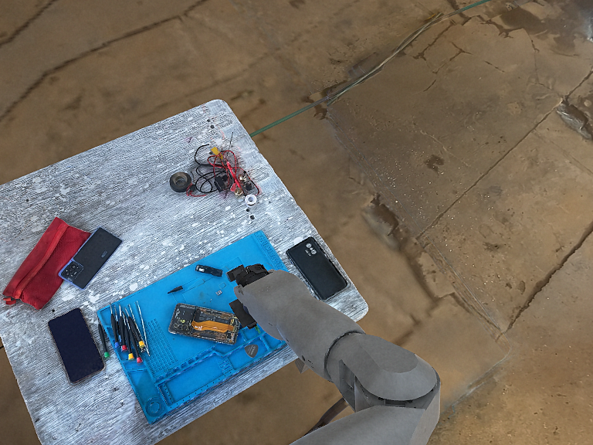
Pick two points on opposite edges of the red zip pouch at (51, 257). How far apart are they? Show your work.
True size ≈ 22.2 cm
Opposite edges: (22, 301), (73, 226)
Size in the image = √((73 - 22)² + (301 - 226)²) = 91 px
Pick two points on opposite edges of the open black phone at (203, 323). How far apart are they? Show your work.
True size ≈ 7.7 cm
Opposite edges: (201, 339), (207, 308)
Size in the image = √((207 - 201)² + (339 - 308)²) = 32 px
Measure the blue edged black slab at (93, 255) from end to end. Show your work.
True size ≈ 16.0 cm
Opposite edges: (70, 283), (112, 234)
Size in the image = √((112 - 70)² + (283 - 234)²) = 65 px
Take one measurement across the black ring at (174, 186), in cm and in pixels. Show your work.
True size ≈ 6.1 cm
Opposite edges: (169, 182), (192, 182)
Size in the image = 192 - 169 = 23 px
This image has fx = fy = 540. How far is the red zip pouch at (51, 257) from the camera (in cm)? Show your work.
Depth = focal length · true size / size in the image = 540 · 22.2 / 91 = 131.7 cm
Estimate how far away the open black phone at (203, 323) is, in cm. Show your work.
Depth = focal length · true size / size in the image = 540 · 7.7 / 32 = 129.9 cm
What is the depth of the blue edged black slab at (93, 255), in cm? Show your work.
Depth = focal length · true size / size in the image = 540 · 16.0 / 65 = 132.9 cm
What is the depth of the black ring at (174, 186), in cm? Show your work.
Depth = focal length · true size / size in the image = 540 · 6.1 / 23 = 143.2 cm
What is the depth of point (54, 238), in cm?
138.6
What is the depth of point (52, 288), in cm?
133.3
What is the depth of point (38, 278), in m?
1.34
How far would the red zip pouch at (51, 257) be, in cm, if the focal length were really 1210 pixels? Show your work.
Depth = focal length · true size / size in the image = 1210 · 22.2 / 91 = 295.2 cm
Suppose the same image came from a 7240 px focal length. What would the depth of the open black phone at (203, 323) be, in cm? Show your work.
Depth = focal length · true size / size in the image = 7240 · 7.7 / 32 = 1742.1 cm
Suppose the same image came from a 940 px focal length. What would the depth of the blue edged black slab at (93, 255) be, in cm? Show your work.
Depth = focal length · true size / size in the image = 940 · 16.0 / 65 = 231.4 cm
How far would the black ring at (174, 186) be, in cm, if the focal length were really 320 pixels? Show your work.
Depth = focal length · true size / size in the image = 320 · 6.1 / 23 = 84.9 cm
